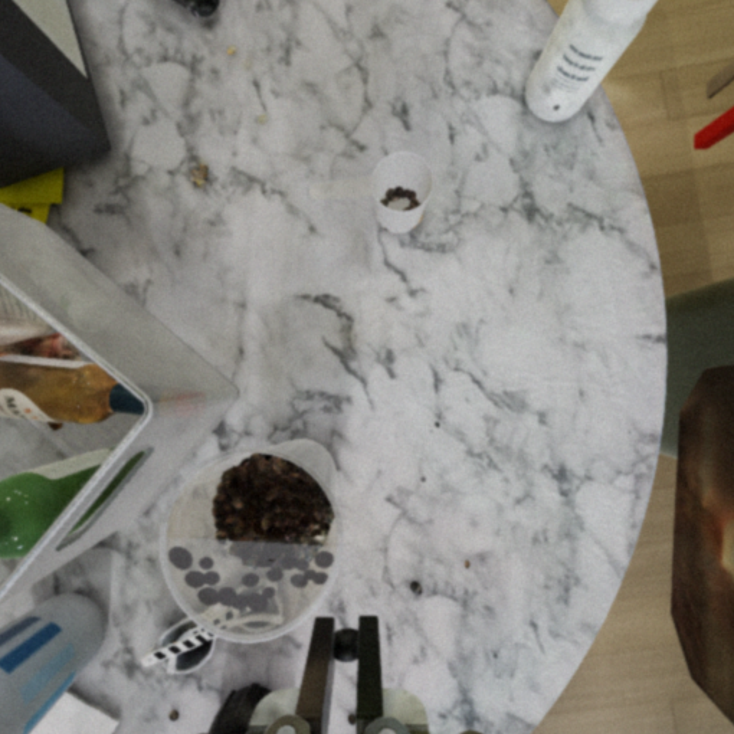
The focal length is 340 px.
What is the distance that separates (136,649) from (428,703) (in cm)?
26.3

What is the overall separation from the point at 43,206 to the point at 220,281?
0.582 ft

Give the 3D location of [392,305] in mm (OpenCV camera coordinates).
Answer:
(22, -55, 304)

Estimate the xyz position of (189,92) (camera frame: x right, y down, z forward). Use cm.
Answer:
(-16.3, -25.1, 31.2)

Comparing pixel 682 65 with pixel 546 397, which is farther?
pixel 682 65

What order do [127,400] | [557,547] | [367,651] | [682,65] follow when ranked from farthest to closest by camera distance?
1. [682,65]
2. [557,547]
3. [127,400]
4. [367,651]

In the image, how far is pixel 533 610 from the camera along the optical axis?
29.6 cm

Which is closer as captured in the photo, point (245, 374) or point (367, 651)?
point (367, 651)

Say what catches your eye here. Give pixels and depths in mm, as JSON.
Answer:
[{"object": "small translucent container", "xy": [393, 195], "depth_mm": 300}, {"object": "white bottle", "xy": [600, 43], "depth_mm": 230}, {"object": "clear cup", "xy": [220, 592], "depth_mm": 180}, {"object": "white sunglasses", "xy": [196, 642], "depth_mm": 279}]

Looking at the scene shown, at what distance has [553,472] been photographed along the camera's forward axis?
29.8 cm

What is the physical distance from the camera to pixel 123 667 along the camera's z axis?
30.5cm

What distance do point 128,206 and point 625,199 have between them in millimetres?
445

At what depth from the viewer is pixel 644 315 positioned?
0.976ft

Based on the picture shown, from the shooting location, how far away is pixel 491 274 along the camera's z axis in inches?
11.88

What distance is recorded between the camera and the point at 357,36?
0.309m

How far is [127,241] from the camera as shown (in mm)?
311

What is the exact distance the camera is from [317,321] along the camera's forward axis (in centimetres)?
30.5

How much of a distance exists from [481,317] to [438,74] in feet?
0.729
